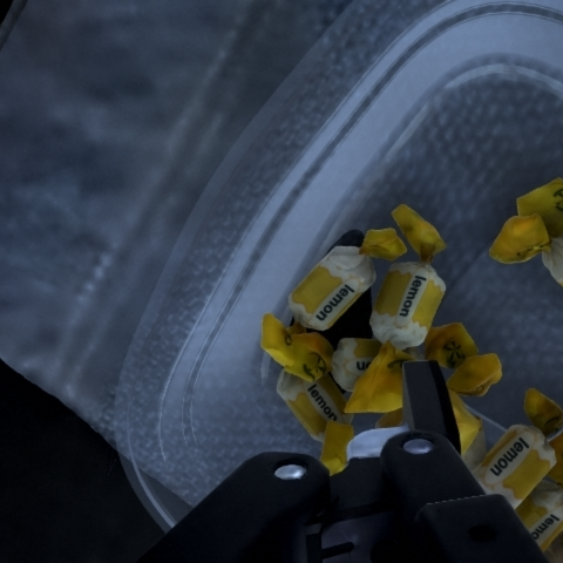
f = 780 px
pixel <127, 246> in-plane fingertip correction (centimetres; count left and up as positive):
+10, +1
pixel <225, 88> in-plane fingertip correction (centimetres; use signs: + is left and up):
+7, +6
